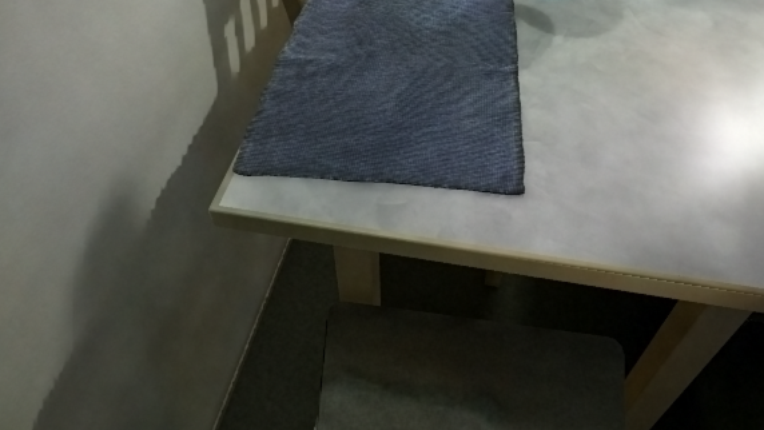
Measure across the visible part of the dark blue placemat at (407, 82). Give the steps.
Real size ≈ 32.9 cm
Opposite edges: (272, 73), (519, 91)
Apparent size = √((519 - 272)² + (91 - 73)²) = 248 px
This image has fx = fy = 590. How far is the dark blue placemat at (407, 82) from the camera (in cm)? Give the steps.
Distance = focal length · real size / apparent size = 590 · 32.9 / 248 = 78.3 cm
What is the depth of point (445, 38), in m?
0.856
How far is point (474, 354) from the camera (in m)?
0.841
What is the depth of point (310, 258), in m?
1.480
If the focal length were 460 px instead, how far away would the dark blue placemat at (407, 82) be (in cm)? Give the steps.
Distance = focal length · real size / apparent size = 460 · 32.9 / 248 = 61.0 cm
